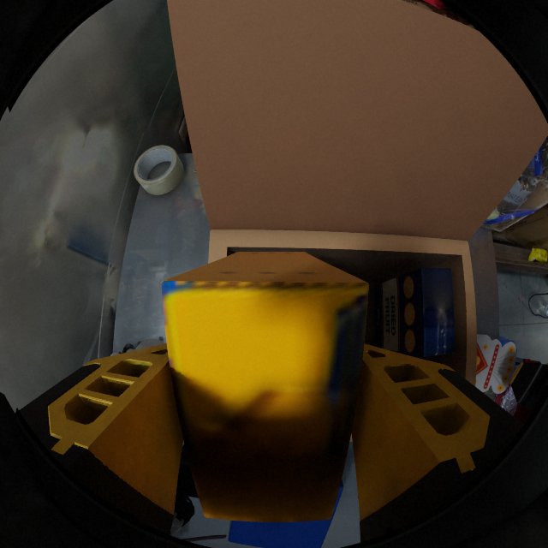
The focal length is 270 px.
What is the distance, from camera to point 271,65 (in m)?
0.136

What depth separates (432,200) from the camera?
0.767ft

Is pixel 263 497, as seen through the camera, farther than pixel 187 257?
No

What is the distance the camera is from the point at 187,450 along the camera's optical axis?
3.07 inches

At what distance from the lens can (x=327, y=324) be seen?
2.81 inches

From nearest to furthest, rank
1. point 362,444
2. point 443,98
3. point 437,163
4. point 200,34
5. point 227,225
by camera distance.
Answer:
point 362,444 → point 200,34 → point 443,98 → point 437,163 → point 227,225

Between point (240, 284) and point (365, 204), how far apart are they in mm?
213

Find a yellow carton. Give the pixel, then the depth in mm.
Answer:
(253, 415), 75 mm

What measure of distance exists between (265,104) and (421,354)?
310mm

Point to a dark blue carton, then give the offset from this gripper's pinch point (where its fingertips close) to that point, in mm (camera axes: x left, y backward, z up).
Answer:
(405, 325), offset (-182, -240, -41)

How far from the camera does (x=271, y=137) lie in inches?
7.37

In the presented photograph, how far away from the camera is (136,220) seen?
19.84 inches

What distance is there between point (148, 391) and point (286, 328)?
0.135 feet

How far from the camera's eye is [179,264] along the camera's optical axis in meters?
0.485

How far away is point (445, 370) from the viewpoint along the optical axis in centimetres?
6.5

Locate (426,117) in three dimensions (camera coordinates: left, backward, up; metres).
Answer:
(-0.115, -0.158, 0.118)

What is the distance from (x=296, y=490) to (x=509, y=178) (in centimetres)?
31.2

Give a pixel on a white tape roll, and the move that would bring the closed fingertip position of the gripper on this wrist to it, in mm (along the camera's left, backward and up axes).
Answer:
[162, 187], offset (219, -393, 202)

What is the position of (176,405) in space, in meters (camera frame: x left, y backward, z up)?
(0.031, -0.076, -0.042)

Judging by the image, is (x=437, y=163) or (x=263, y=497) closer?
(x=263, y=497)
